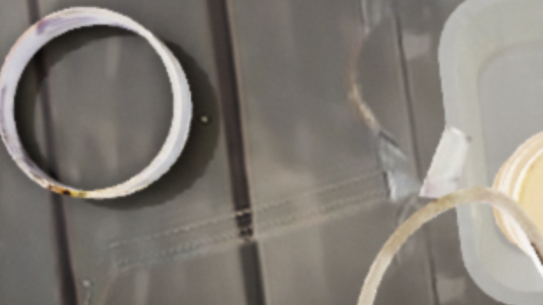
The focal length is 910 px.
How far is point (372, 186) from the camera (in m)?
0.392
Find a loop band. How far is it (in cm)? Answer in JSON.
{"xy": [454, 146], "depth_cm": 22.8}
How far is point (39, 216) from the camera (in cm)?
41.0
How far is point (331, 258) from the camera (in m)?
0.393
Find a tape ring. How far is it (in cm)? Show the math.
Position in the image: (46, 27)
Opposite edges: (92, 7), (92, 198)
Size in pixels = 198 − 7 = 191 px
True size ≈ 8.2 cm
Distance = focal length × true size / size in pixels = 910 × 8.2 / 191 = 39.1 cm
